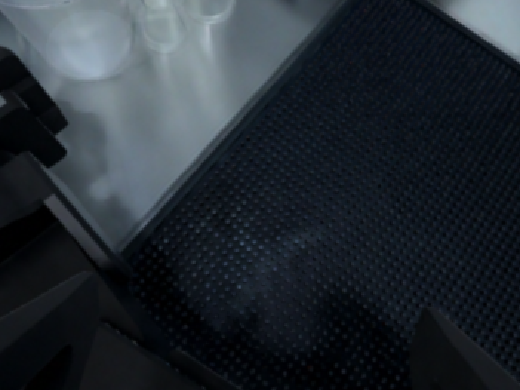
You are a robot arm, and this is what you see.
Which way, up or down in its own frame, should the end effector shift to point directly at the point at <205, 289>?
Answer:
down
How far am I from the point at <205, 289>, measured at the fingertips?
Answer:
about 25.6 centimetres
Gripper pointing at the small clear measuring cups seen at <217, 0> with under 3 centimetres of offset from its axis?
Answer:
no
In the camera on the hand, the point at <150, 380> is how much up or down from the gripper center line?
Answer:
8.2 centimetres down
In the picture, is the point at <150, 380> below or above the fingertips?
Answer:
below
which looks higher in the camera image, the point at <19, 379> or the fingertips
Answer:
the fingertips
